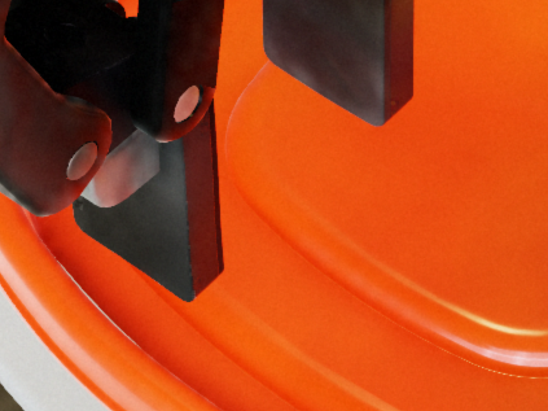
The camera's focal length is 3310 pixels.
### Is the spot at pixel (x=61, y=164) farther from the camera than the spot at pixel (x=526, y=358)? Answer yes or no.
No.

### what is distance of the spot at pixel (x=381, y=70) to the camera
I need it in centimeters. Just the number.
44

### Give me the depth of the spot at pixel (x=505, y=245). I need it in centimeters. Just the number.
49

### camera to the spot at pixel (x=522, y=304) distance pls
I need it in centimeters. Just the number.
49

